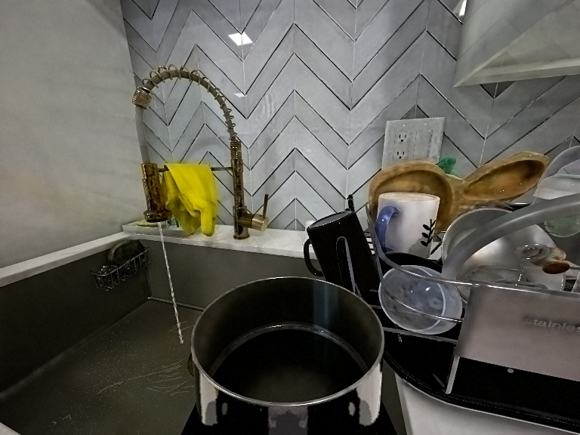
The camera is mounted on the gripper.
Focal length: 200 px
How much distance separates the camera from the point at [139, 125]?
A) 0.386 m
B) 1.042 m
C) 0.634 m
D) 0.235 m
A) 0.386 m

How much distance separates the camera from the faucet at pixel [240, 230]?
A) 0.583 m
B) 2.639 m
C) 1.240 m
D) 0.274 m
A) 0.583 m

How much distance separates the camera from the point at [26, 412]?
A) 0.235 m
B) 0.382 m
B) 0.382 m

